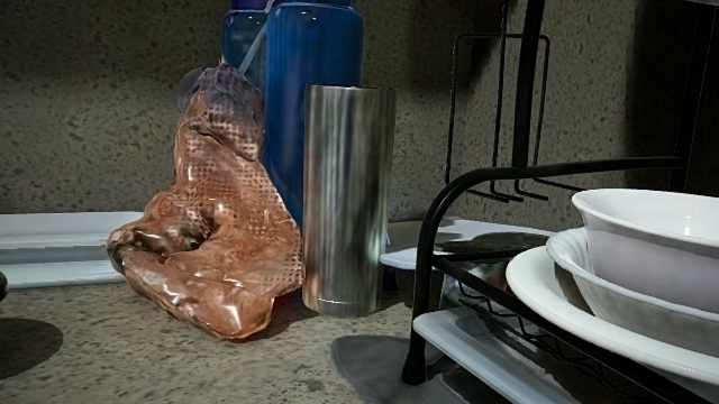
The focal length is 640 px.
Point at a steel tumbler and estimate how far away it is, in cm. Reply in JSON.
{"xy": [353, 244], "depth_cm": 51.0}
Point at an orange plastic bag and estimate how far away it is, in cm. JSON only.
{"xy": [221, 266], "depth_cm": 50.7}
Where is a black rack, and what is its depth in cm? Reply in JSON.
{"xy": [499, 359], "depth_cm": 34.4}
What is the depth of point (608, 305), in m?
0.311
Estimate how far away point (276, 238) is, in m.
0.545
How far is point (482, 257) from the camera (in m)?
0.426
